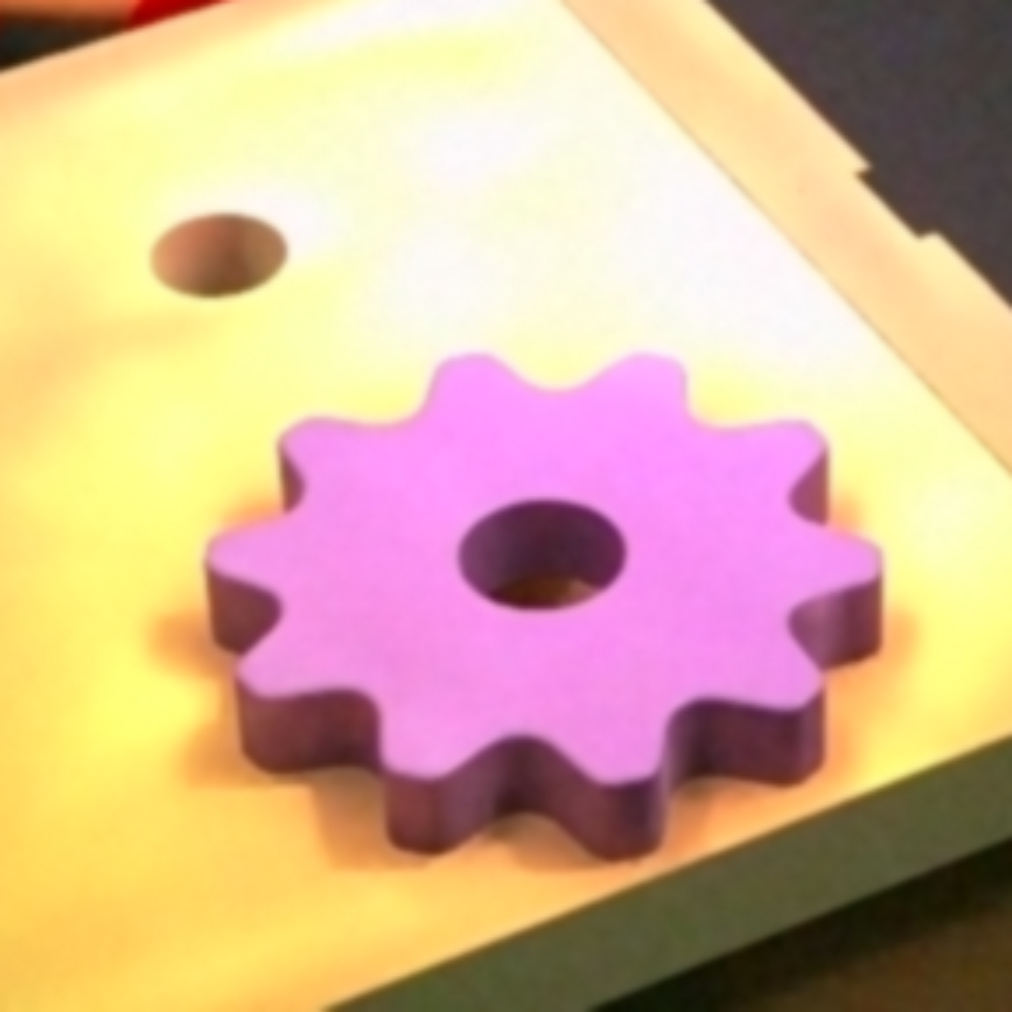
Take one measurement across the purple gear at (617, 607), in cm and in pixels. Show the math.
Real size ≈ 5.4 cm
Edges: (210, 607), (881, 607)
Size in the image = 881 - 210 = 671 px
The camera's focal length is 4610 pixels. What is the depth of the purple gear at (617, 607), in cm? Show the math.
Distance from the camera = focal length · real size / size in the image = 4610 · 5.4 / 671 = 37.1 cm
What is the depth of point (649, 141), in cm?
42.6
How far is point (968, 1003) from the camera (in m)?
0.385
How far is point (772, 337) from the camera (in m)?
0.402
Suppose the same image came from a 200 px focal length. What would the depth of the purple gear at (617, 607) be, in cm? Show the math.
Distance from the camera = focal length · real size / size in the image = 200 · 5.4 / 671 = 1.6 cm
